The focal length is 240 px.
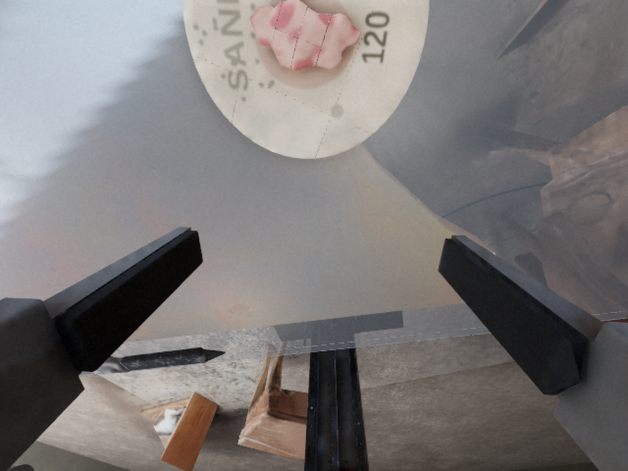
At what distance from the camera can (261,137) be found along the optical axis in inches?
4.63

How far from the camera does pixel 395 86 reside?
0.343 ft

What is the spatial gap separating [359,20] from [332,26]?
12 millimetres

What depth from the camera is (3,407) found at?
35mm

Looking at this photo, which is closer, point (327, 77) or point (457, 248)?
point (457, 248)

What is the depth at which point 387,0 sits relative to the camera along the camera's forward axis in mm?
90

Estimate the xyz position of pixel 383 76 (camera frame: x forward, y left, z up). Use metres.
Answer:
(0.102, -0.029, 0.067)

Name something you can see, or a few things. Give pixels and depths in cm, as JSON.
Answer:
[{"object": "dark pointed knife", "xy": [206, 354], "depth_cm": 22.3}, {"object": "round cream disc", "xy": [229, 53], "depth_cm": 10.0}]

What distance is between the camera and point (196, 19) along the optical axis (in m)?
0.09

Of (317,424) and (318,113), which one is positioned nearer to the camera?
(318,113)

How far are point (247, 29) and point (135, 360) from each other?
0.28 m

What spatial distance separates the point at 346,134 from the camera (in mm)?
116

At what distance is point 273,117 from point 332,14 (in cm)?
4.4

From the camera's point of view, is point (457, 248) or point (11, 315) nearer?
point (11, 315)

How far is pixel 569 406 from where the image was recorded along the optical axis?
1.64 inches

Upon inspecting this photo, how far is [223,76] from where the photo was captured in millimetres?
104

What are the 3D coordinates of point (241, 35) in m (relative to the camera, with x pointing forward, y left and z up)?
(0.097, 0.029, 0.079)

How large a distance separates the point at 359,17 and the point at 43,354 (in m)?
0.13
